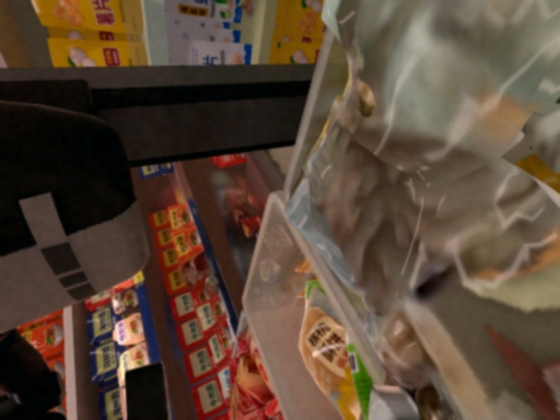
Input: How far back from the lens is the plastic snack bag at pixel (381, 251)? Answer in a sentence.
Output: Measured from the camera, the plastic snack bag at pixel (381, 251) is 17.8 centimeters away.
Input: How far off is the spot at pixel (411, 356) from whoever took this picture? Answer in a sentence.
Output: Seen from the camera, the spot at pixel (411, 356) lies at a depth of 16.2 centimeters.
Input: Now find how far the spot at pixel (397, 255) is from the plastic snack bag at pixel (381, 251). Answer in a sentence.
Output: The Euclidean distance from the plastic snack bag at pixel (381, 251) to the spot at pixel (397, 255) measures 2.1 centimeters.
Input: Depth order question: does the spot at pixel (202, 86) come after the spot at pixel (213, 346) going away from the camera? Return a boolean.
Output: false
